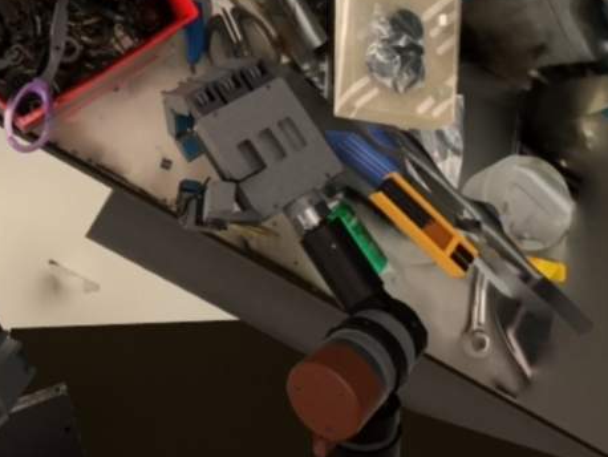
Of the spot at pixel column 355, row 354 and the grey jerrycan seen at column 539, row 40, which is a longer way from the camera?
grey jerrycan seen at column 539, row 40
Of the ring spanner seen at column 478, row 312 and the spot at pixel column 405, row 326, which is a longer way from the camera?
ring spanner seen at column 478, row 312
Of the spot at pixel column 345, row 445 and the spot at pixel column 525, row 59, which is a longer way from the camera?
spot at pixel column 525, row 59
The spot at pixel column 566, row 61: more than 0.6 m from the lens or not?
Yes
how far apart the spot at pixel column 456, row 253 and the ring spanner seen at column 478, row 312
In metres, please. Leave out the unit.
0.133
